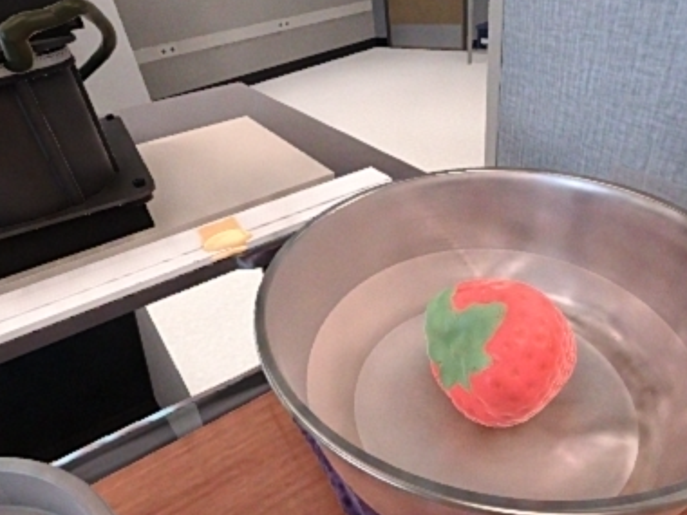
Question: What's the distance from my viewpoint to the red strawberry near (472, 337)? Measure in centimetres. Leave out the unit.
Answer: 11.4

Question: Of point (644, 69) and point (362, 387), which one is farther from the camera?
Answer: point (644, 69)

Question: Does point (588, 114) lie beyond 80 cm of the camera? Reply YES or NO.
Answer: NO

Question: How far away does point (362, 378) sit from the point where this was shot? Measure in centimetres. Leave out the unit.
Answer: 14.6

